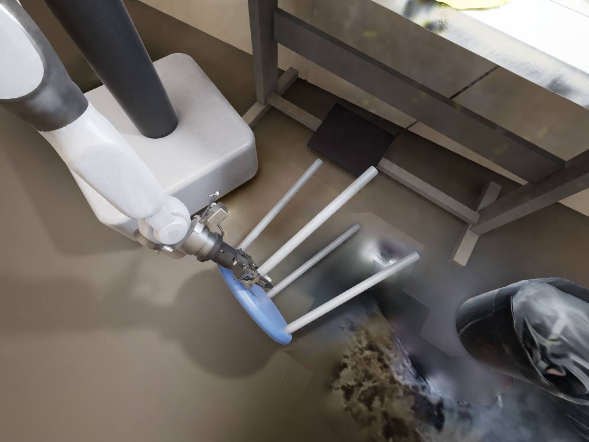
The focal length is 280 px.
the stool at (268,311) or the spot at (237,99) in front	The stool at (268,311)
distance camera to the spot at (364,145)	1100 mm
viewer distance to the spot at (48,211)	1035 mm
